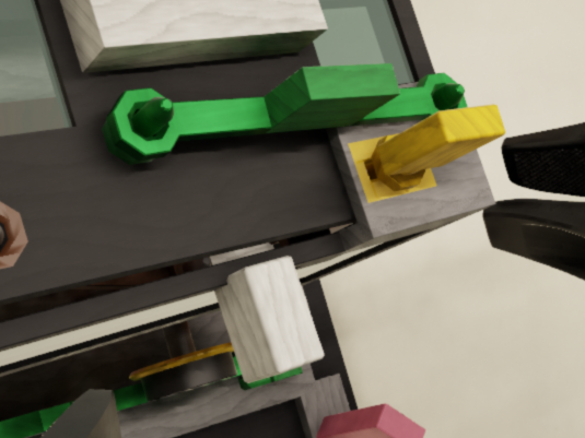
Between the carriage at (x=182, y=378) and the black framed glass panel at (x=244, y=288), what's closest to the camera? The black framed glass panel is closer.
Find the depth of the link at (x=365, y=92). The link at (x=365, y=92) sits about 23.0 centimetres away.
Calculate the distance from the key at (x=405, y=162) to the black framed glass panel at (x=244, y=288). roughly 4.9 centimetres
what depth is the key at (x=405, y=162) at Roughly 23.9 centimetres.
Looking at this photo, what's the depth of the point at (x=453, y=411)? Roughly 50.8 centimetres.
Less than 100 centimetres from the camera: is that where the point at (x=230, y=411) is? yes
